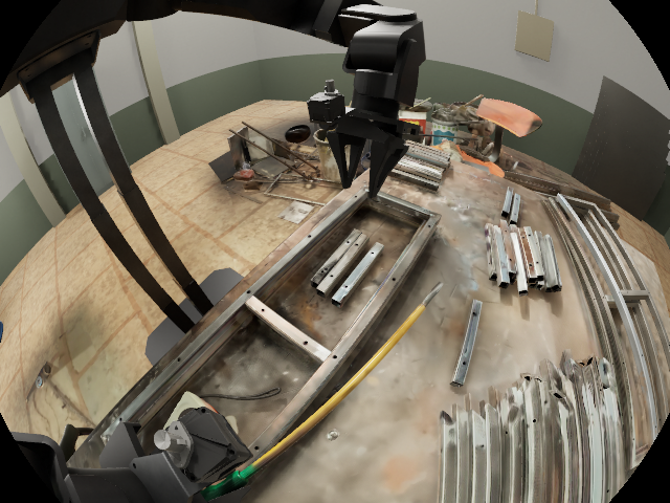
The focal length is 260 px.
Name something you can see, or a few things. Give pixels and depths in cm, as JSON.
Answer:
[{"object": "short steel tube", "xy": [469, 331], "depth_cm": 28.9}, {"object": "loose steel tube", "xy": [343, 291], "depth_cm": 34.5}, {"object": "green handled screwdriver", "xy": [238, 476], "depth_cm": 13.8}]

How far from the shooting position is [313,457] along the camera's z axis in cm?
21.2

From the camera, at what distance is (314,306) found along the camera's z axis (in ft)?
1.15

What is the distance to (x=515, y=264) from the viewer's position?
1.091ft

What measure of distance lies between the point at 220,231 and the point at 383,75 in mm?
1788

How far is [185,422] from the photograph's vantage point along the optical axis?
73mm

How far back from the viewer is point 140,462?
0.237 ft

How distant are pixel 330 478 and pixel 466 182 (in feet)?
2.08

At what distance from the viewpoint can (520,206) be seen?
0.49 m

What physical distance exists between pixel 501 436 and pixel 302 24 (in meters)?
0.71

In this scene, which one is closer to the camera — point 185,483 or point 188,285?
point 185,483

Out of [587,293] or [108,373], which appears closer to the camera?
[587,293]

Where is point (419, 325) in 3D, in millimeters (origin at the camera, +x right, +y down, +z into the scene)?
(112, 98, 318)

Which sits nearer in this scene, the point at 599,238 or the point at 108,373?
the point at 599,238

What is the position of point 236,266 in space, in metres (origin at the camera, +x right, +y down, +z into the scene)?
(-0.617, 0.095, 1.515)

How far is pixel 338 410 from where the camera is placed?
25.0cm

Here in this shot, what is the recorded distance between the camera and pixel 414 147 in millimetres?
622

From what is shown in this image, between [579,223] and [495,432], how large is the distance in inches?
19.12
